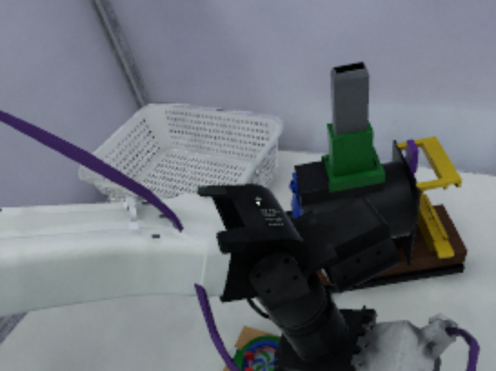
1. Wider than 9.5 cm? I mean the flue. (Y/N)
N
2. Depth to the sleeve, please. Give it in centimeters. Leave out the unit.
49.7
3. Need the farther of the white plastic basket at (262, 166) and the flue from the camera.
white plastic basket
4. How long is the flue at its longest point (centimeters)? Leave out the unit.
7.3
